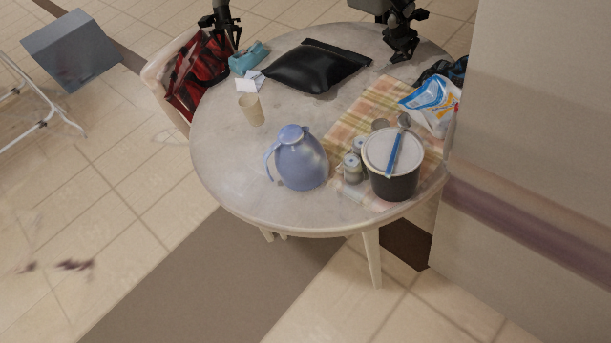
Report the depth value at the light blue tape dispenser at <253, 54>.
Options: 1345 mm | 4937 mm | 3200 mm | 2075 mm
1345 mm
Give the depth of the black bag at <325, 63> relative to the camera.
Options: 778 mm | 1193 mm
1193 mm
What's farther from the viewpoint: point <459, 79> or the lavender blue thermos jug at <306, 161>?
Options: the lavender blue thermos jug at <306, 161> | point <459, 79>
point <459, 79>
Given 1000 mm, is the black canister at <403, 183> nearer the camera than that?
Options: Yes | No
Yes
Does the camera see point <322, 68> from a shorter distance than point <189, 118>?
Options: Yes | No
Yes
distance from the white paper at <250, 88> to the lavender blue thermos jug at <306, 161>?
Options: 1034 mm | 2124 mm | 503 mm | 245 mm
503 mm
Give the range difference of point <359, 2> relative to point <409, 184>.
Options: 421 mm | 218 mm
421 mm
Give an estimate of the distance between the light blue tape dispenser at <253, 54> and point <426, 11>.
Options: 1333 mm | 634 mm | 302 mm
634 mm
